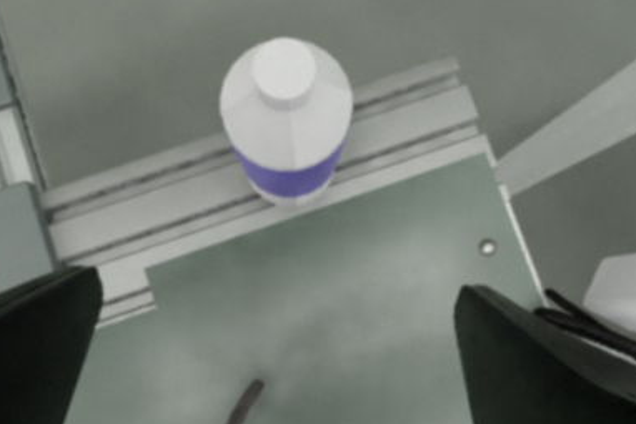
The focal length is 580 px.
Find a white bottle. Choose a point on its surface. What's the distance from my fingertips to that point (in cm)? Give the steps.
Where the fingertips would meet: pixel (270, 271), depth ≈ 14.2 cm
White bottle: pixel (300, 123), depth ≈ 20.3 cm
Ahead = object depth − fingertip depth = 20.3 − 14.2 = 6.1 cm
Right of the fingertips ≈ 0.7 cm
Down from the fingertips ≈ -4.9 cm
Distance = √(ahead² + right² + down²) = √(6.1² + 0.7² + (-4.9)²) = 7.9 cm
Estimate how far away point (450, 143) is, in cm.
32.6
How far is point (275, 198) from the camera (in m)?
0.301
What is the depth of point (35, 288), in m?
0.123
